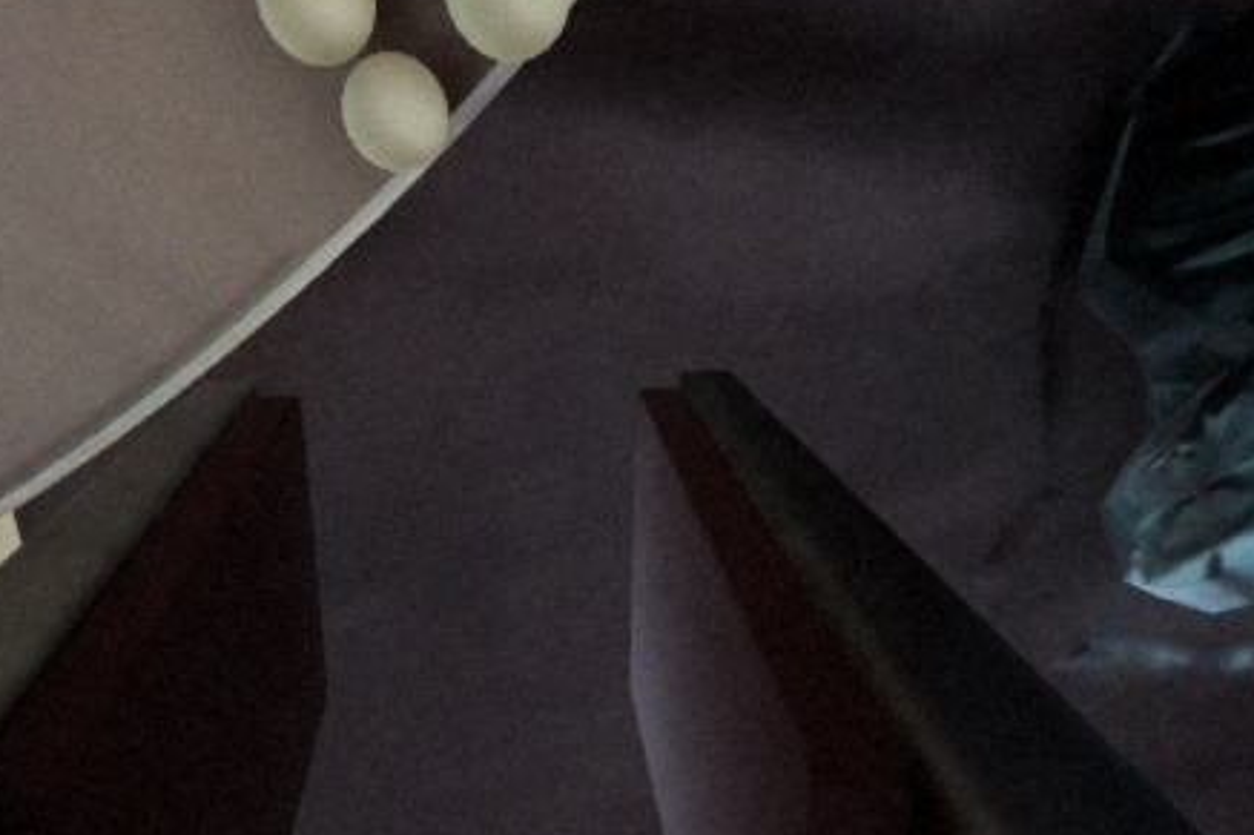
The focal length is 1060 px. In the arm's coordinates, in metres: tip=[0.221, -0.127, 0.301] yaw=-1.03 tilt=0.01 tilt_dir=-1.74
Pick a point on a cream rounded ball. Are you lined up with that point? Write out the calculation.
Cream rounded ball: at (397, 136)
Spot straight below the gripper: (481, 155)
Offset right in the image: about -0.008 m
Offset up in the image: about 0.026 m
Image right, in the arm's axes = (cos(yaw), sin(yaw)) = (cos(-1.03), sin(-1.03)) = (0.515, -0.857)
Image up, in the arm's axes = (-sin(yaw), cos(yaw)) = (0.857, 0.515)
Move = offset right * image right + offset up * image up = -0.008 * (0.515, -0.857) + 0.026 * (0.857, 0.515) = (0.018, 0.020) m
Goal = tip + move = (0.221, -0.127) + (0.018, 0.020) = (0.239, -0.107) m
Distance to move = sqrt(0.018^2 + 0.020^2) = 0.027 m
Lined up (within 0.02 m)? 0.027 >= 0.02, so no
